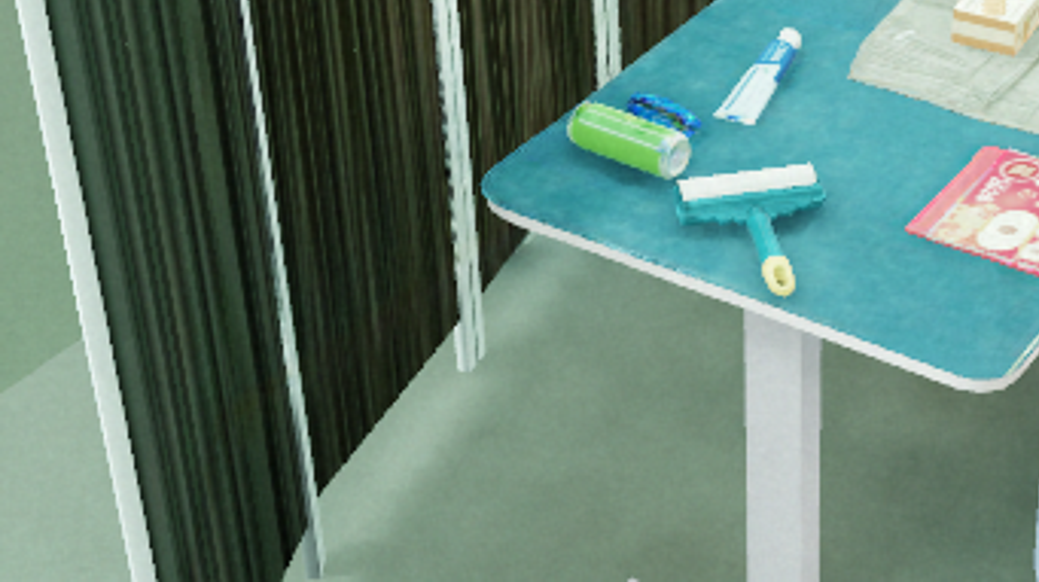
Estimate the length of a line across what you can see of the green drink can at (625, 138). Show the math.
Actual size ≈ 15.5 cm
Endpoints: (569, 118), (688, 160)
Size in the image = √((688 - 569)² + (160 - 118)²) = 126 px
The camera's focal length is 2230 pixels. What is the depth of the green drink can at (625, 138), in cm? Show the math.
Distance = focal length · actual size / size in the image = 2230 · 15.5 / 126 = 274.3 cm
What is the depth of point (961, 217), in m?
2.575
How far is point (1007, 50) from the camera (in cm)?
290.8
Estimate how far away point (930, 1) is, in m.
3.036
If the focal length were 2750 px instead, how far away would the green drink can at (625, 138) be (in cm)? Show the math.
Distance = focal length · actual size / size in the image = 2750 · 15.5 / 126 = 338.3 cm
